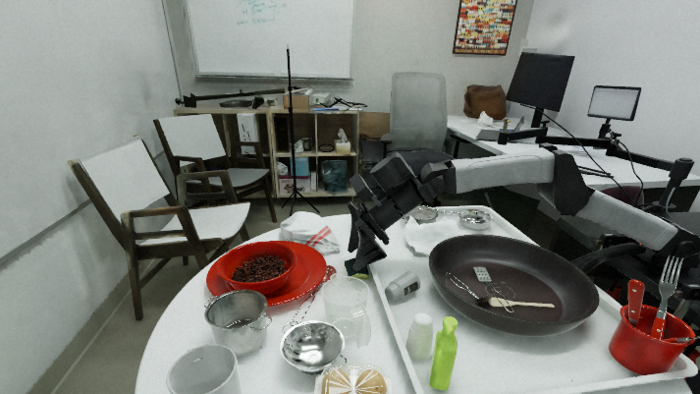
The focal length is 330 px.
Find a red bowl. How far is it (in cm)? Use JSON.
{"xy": [283, 252], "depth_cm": 76.5}
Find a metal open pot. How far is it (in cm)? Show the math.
Pixel: (242, 323)
Edge pixels: (230, 291), (248, 353)
Apparent span = sqrt((248 - 230)^2 + (353 - 291)^2) = 65 px
Actual span: about 11.2 cm
Depth = focal length * actual span / apparent span = 330 * 11.2 / 65 = 56.9 cm
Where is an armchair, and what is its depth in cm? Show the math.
Pixel: (138, 177)
Edge pixels: (114, 236), (232, 184)
Apparent span = sqrt((232 - 114)^2 + (236 - 184)^2) = 129 px
Actual span: about 59.5 cm
Depth = focal length * actual span / apparent span = 330 * 59.5 / 129 = 152.2 cm
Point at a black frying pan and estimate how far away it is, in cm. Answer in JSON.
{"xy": [508, 269], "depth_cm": 78.7}
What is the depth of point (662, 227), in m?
0.662
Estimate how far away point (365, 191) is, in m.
0.650
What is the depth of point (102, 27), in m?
1.648
